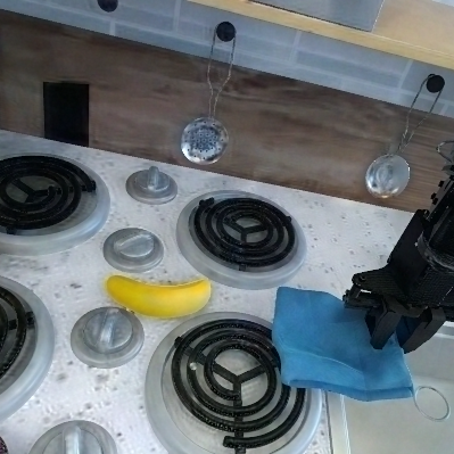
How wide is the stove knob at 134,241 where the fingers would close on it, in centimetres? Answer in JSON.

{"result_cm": 3.4}

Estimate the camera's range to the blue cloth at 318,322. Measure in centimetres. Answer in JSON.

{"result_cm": 40.4}

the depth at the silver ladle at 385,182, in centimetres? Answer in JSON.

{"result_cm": 55.7}

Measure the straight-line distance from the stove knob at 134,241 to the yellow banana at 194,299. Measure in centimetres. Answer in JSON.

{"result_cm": 8.4}

